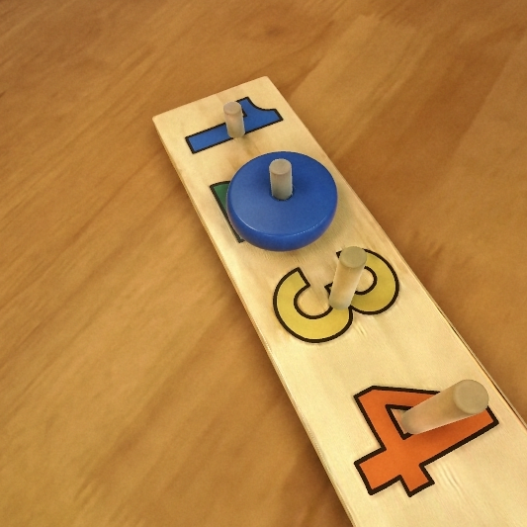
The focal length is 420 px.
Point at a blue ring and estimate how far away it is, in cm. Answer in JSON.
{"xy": [263, 218], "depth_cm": 13.7}
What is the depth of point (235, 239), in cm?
14.6
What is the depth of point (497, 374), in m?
0.13
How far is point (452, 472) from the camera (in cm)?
11.1
